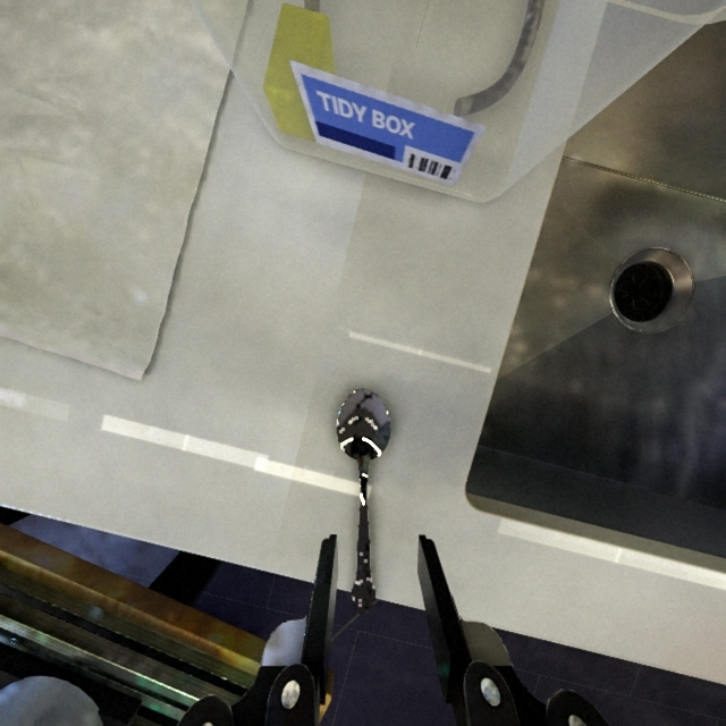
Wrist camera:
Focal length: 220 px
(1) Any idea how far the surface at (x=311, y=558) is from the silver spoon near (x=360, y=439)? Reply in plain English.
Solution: The vector from the surface at (x=311, y=558) to the silver spoon near (x=360, y=439) has a length of 97 mm.
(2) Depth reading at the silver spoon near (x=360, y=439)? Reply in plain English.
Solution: The distance from the camera to the silver spoon near (x=360, y=439) is 155 mm.
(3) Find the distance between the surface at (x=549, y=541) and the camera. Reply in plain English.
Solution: The distance between the camera and the surface at (x=549, y=541) comes out to 162 mm.
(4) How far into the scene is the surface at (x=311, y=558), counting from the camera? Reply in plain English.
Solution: The camera sees the surface at (x=311, y=558) at a depth of 163 mm.
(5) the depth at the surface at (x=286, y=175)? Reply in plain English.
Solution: The range from the camera to the surface at (x=286, y=175) is 148 mm.
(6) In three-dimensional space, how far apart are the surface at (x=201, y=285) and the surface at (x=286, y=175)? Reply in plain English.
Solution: Measured point to point, the surface at (x=201, y=285) and the surface at (x=286, y=175) are 93 mm apart.
